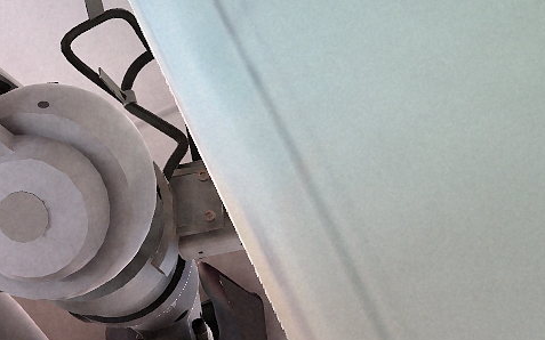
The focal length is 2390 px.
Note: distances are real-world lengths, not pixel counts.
Straight-line distance, point 157,209 to point 55,48? -> Approximately 40.3cm
Point 55,48 nearer to the lens than point 200,26? (Y/N) -> N
Report the depth value at point 157,209. -> Approximately 109.0cm
Is the separation between point 34,313 and the camera under 300cm? (Y/N) -> Y
Distance from point 34,313 to point 31,49? -> Approximately 16.9cm
What depth would a depth sensor at the camera report for point 59,181? -> Approximately 99.9cm
What's the extra depth of point 31,49 beyond point 538,234? -> Approximately 49.6cm
